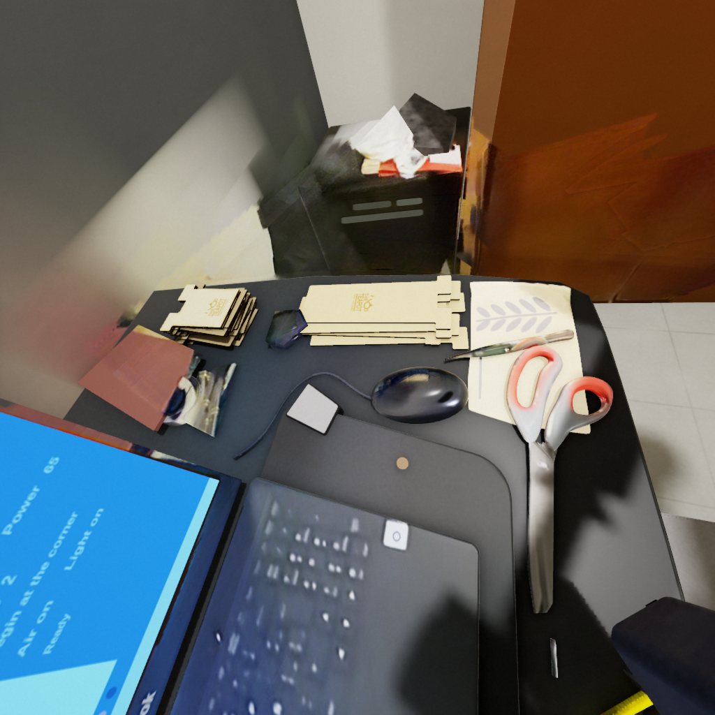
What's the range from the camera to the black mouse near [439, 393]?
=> 30.4 cm.
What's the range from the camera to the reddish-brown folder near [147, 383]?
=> 41.1 cm.
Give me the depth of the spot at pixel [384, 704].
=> 20.5 cm.
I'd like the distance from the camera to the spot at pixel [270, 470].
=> 31.8 cm.
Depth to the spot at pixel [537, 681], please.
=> 21.5 cm.
